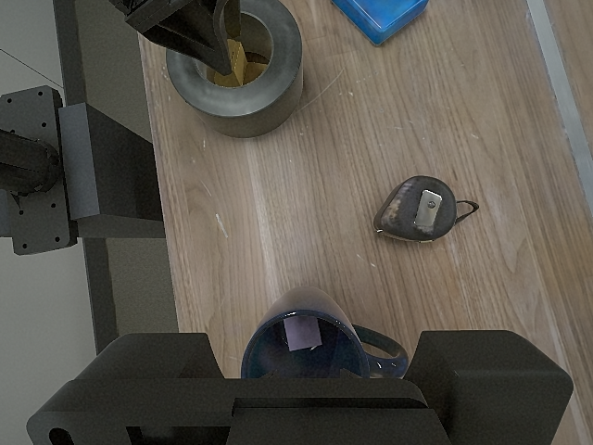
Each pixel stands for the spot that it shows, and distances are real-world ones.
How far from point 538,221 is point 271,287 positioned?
0.29 metres

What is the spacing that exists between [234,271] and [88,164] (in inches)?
8.65

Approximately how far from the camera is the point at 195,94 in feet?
0.73

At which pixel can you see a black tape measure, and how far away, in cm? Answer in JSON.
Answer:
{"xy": [410, 219], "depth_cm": 21.8}

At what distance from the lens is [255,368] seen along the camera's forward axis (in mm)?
169

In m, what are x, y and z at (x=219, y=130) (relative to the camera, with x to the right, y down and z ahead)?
(-0.086, -0.102, 0.258)

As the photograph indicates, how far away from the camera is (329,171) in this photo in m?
0.26

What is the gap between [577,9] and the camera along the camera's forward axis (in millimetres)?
263

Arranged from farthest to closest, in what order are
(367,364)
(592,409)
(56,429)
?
(592,409), (367,364), (56,429)

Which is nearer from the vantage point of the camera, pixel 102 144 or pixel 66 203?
pixel 66 203

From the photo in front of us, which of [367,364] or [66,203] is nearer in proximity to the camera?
[367,364]

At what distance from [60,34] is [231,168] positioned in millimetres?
1672

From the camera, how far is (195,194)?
0.878 feet

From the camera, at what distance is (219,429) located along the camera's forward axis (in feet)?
0.12

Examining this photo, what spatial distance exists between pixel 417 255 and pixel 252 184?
198mm

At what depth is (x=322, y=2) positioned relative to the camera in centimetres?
27.7

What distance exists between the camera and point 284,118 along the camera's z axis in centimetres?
26.0

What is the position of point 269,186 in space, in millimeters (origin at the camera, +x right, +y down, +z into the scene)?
(-31, -41, 264)
